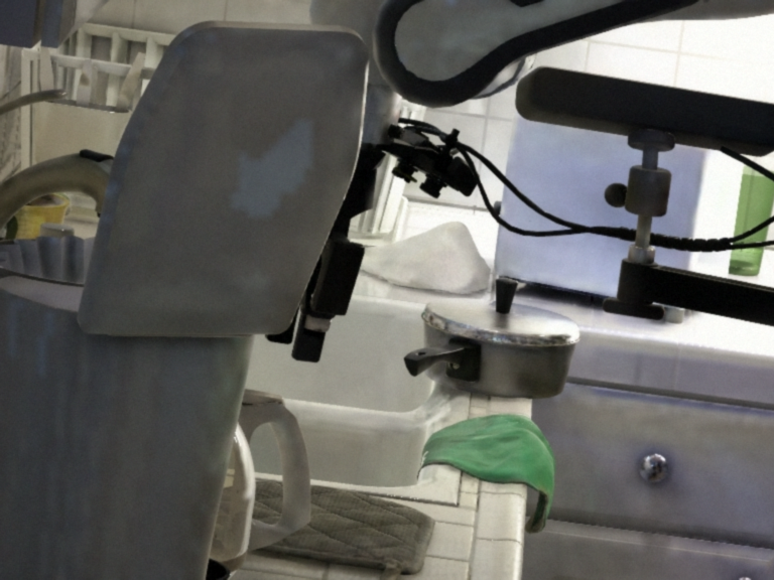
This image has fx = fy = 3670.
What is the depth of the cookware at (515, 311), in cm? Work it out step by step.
Real span ≈ 13.9 cm
Endpoints: (431, 301), (570, 318)
Span in the image = √((570 - 431)² + (318 - 301)²) = 140 px
Depth = focal length · real span / span in the image = 3670 · 13.9 / 140 = 364.4 cm
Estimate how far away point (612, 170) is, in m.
4.024
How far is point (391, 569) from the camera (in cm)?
288.6
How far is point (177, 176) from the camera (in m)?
2.191
